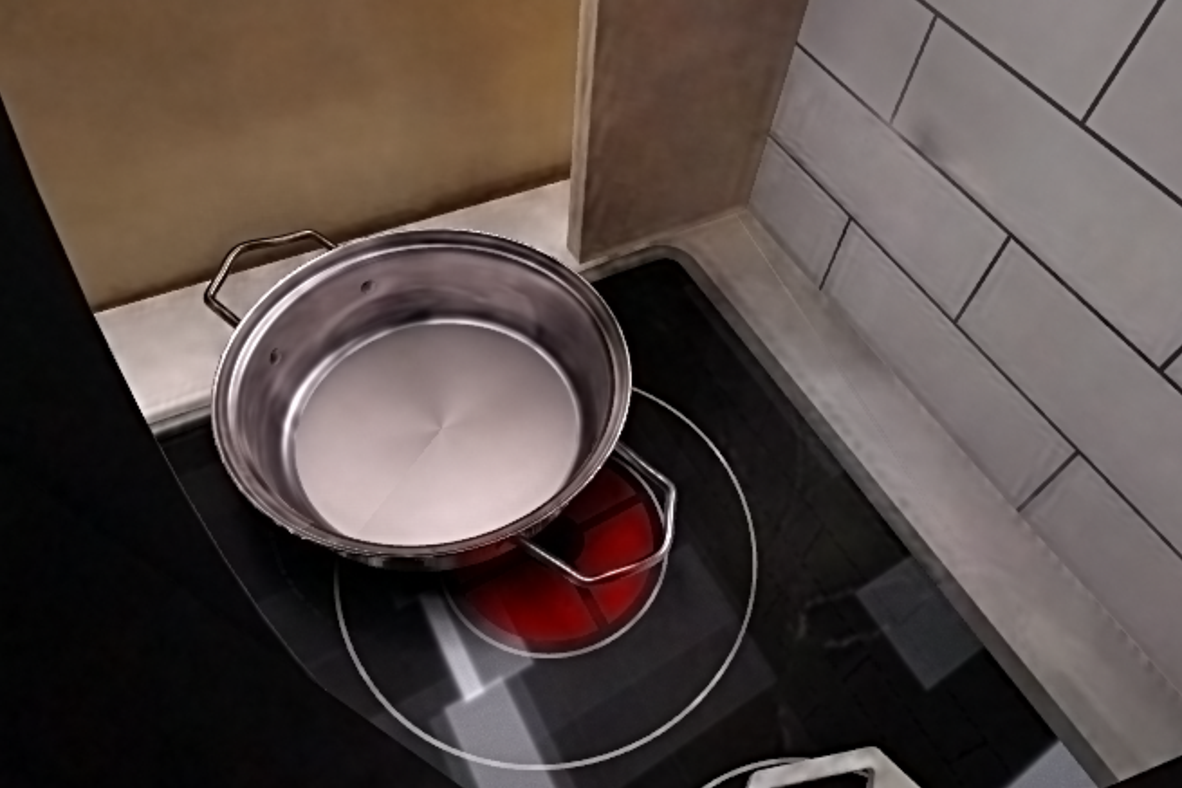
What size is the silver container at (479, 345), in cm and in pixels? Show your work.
Physical size ~ 9.7 cm
Edges: (213, 384), (626, 416)
Apparent size = sqrt((626 - 213)**2 + (416 - 384)**2) = 414 px
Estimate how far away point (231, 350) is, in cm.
19.8
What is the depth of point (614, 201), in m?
0.263
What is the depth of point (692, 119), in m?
0.255
